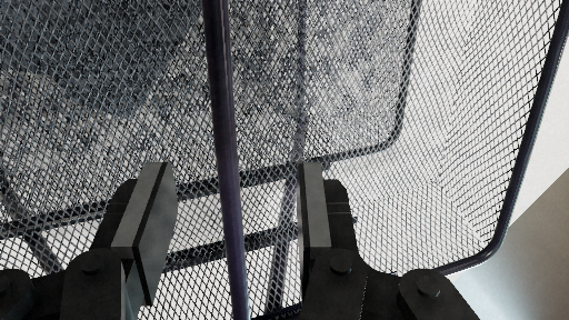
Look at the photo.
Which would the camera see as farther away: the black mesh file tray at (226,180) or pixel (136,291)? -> the black mesh file tray at (226,180)
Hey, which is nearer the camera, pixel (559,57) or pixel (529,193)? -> pixel (559,57)
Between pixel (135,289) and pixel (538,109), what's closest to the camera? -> pixel (135,289)
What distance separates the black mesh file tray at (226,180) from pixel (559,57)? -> 170 millimetres
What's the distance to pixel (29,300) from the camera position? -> 108 millimetres
